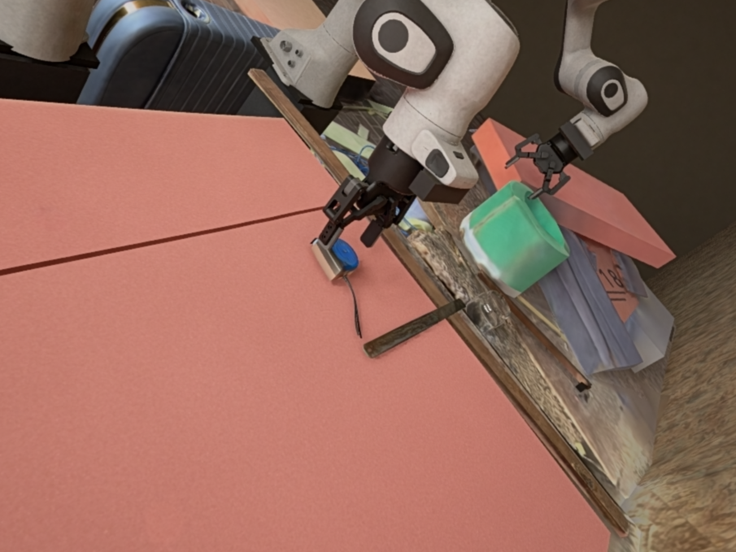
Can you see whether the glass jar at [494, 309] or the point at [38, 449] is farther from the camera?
That's the glass jar at [494, 309].

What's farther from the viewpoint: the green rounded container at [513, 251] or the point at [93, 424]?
The green rounded container at [513, 251] sits farther back.

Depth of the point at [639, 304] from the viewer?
The point at [639, 304] sits about 1.82 m away.

